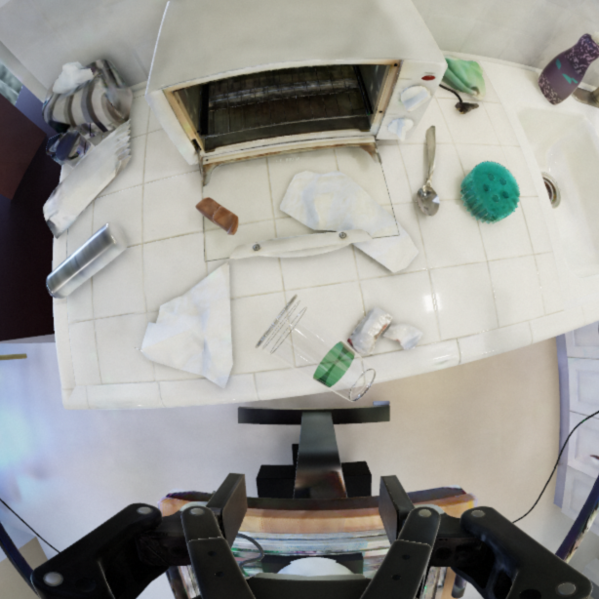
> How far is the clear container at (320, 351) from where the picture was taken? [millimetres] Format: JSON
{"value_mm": 380}
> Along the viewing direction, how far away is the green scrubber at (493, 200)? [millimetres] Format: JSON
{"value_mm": 421}
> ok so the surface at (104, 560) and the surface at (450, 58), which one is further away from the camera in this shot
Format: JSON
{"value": "surface at (450, 58)"}
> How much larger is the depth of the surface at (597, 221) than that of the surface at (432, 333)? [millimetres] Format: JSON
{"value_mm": 113}
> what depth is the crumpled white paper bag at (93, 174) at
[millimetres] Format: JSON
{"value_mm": 464}
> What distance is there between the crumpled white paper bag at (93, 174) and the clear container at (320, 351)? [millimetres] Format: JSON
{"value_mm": 505}
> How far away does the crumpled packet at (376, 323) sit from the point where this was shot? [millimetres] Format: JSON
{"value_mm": 439}
